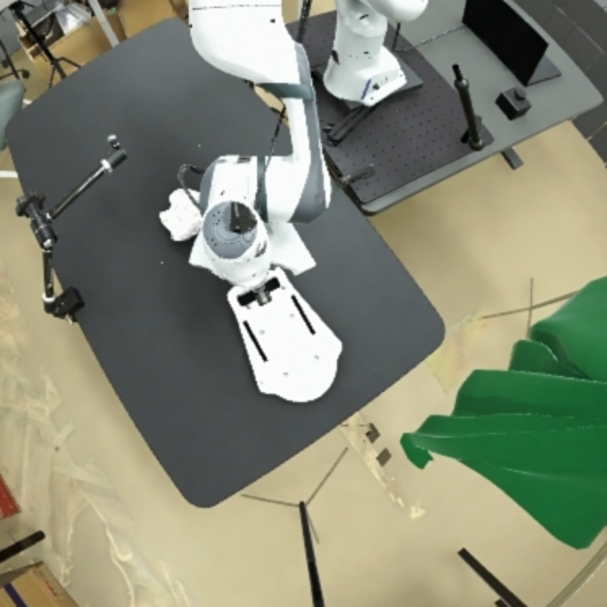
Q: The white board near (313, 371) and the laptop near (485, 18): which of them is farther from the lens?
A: The laptop
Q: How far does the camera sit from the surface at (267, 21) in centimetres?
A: 34cm
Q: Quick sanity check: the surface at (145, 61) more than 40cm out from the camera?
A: Yes
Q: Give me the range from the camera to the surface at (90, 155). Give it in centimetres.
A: 87cm
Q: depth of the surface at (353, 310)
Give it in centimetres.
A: 82cm
